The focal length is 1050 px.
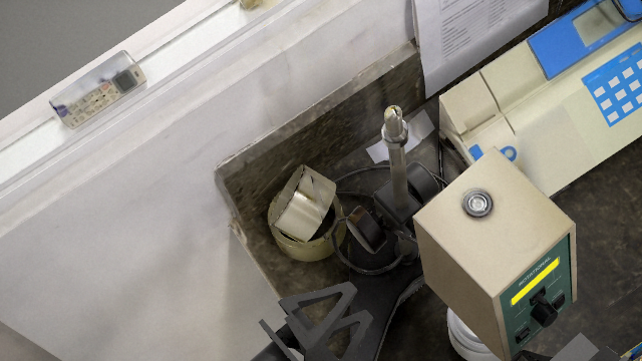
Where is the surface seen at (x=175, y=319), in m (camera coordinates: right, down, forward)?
(-0.217, 0.206, 1.559)

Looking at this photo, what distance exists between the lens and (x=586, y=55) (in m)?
1.311

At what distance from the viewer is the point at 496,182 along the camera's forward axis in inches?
37.63

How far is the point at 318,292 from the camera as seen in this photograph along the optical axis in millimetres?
1105

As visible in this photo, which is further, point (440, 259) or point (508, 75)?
point (508, 75)

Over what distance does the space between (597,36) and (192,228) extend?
0.565 meters

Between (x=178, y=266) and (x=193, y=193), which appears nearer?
(x=193, y=193)

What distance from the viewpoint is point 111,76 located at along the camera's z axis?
104.8cm

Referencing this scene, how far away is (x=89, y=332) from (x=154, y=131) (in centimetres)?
42.2

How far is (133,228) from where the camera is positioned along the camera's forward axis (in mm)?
1250

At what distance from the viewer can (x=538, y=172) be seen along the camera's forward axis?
131.1 centimetres

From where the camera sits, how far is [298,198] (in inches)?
49.70

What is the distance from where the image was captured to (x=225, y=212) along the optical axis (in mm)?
1364

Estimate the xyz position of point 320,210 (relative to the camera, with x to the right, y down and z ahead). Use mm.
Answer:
(-1, 36, 1266)

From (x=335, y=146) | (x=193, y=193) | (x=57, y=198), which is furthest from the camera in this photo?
(x=335, y=146)

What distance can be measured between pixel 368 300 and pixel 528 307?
318mm

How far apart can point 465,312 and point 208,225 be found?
433 millimetres
